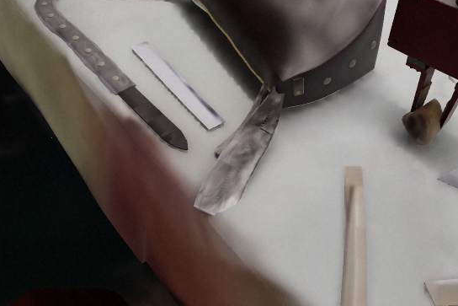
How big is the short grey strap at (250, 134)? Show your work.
Real size ≈ 16.7 cm
Edges: (209, 213), (275, 88)
Size in the image = sqrt((275 - 209)^2 + (213 - 88)^2) = 141 px
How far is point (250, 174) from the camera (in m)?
0.496
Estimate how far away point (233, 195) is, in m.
0.481
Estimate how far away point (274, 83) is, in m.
0.535
